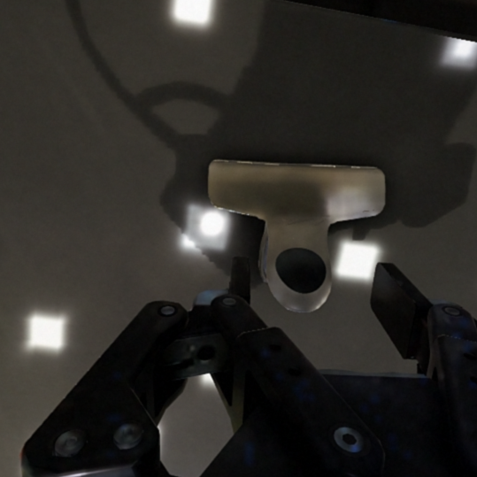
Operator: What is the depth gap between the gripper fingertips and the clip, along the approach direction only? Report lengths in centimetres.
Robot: approximately 1.6 cm
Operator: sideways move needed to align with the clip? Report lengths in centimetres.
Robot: 0.2 cm to the left
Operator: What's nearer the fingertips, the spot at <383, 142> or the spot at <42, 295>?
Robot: the spot at <383, 142>
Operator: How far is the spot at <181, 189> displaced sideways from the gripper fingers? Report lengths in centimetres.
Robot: 6.1 cm to the left
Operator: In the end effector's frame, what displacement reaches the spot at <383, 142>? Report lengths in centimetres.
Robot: 4.4 cm to the right / 5.3 cm up / 4.9 cm forward
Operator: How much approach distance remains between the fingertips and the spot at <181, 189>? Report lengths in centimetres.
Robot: approximately 4.8 cm
